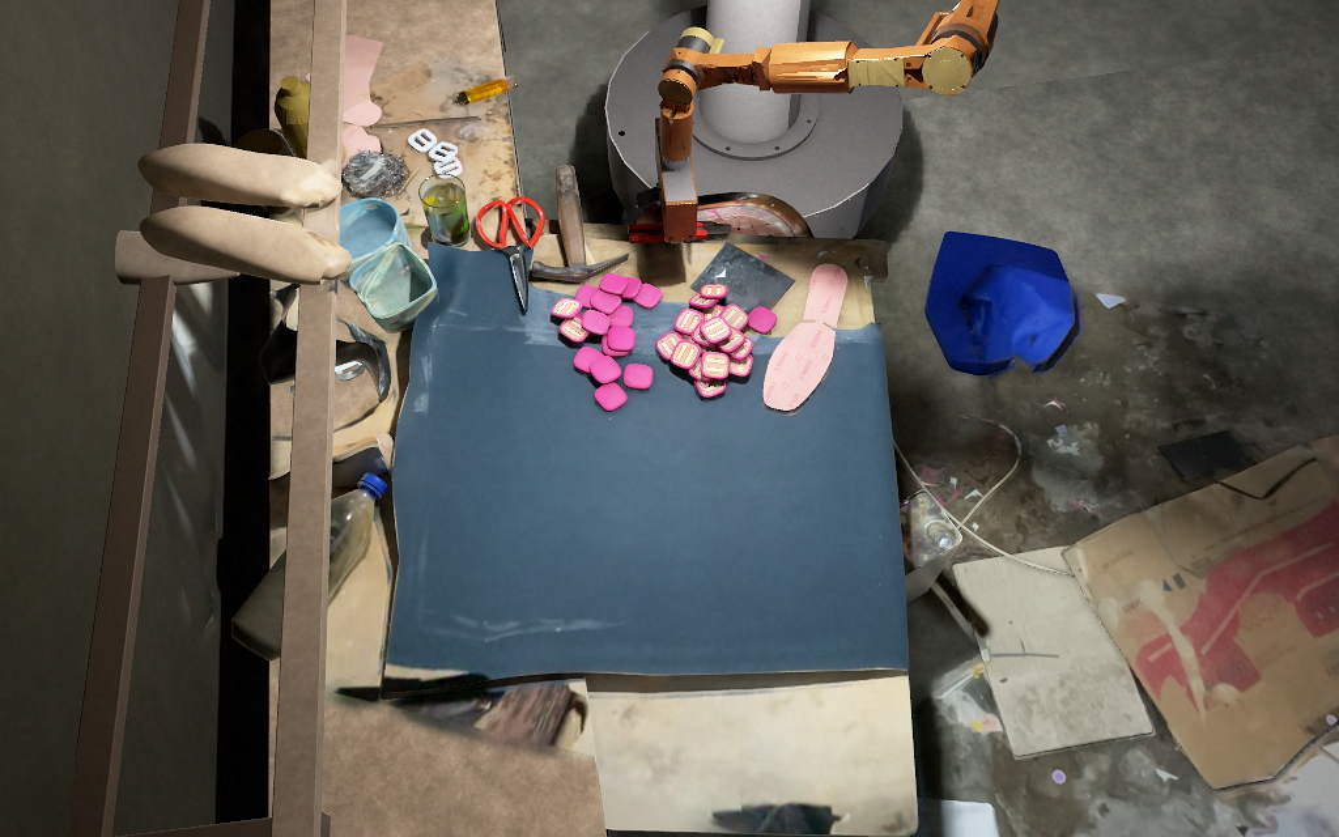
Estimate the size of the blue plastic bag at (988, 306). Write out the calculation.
Real size ≈ 28.7 cm
Edges: (927, 296), (1074, 320)
Size in pixels = sqrt((1074 - 927)^2 + (320 - 296)^2) = 149 px
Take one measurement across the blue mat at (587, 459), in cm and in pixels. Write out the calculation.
Real size ≈ 67.1 cm
Edges: (392, 468), (892, 446)
Size in pixels = sqrt((892 - 392)^2 + (468 - 446)^2) = 500 px
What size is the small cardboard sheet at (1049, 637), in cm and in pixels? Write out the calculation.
Real size ≈ 31.0 cm
Edges: (1026, 565), (1083, 743)
Size in pixels = sqrt((1083 - 1026)^2 + (743 - 565)^2) = 187 px
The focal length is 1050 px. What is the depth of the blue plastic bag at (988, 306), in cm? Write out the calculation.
Depth = focal length * real size / size in pixels = 1050 * 28.7 / 149 = 202.2 cm
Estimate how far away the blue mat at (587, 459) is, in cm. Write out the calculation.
Depth = focal length * real size / size in pixels = 1050 * 67.1 / 500 = 140.9 cm
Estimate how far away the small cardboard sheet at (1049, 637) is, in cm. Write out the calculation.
Depth = focal length * real size / size in pixels = 1050 * 31.0 / 187 = 174.1 cm
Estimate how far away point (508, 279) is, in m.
1.519
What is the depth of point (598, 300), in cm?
150.6
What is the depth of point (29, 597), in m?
0.940
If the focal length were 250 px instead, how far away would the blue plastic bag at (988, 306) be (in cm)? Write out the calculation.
Depth = focal length * real size / size in pixels = 250 * 28.7 / 149 = 48.2 cm
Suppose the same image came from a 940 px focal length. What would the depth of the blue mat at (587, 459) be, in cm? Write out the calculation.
Depth = focal length * real size / size in pixels = 940 * 67.1 / 500 = 126.1 cm
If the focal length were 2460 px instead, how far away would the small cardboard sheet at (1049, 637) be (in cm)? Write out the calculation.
Depth = focal length * real size / size in pixels = 2460 * 31.0 / 187 = 407.8 cm
